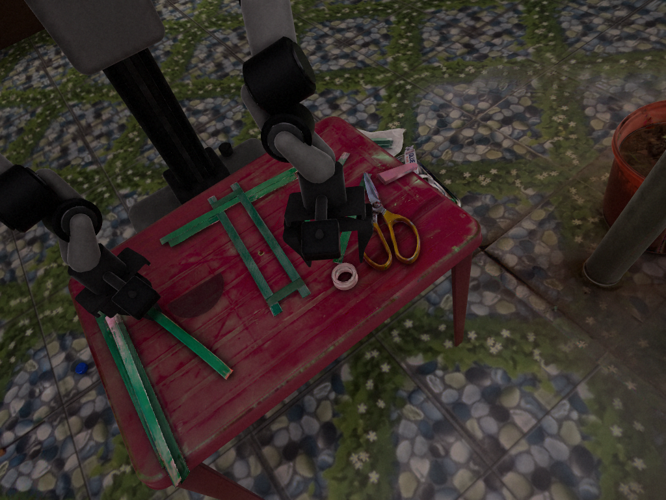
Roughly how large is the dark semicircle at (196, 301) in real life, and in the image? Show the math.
Actual size: about 8.8 cm
Endpoints: (175, 315), (223, 285)
Size in pixels = sqrt((223 - 175)^2 + (315 - 285)^2) = 57 px
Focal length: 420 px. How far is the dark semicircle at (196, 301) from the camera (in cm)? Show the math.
Depth = focal length * actual size / size in pixels = 420 * 8.8 / 57 = 64.8 cm
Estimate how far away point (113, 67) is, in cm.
83.5
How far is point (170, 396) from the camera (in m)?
0.604
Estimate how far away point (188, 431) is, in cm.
57.1
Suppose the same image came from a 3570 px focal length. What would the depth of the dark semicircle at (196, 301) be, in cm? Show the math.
Depth = focal length * actual size / size in pixels = 3570 * 8.8 / 57 = 551.2 cm
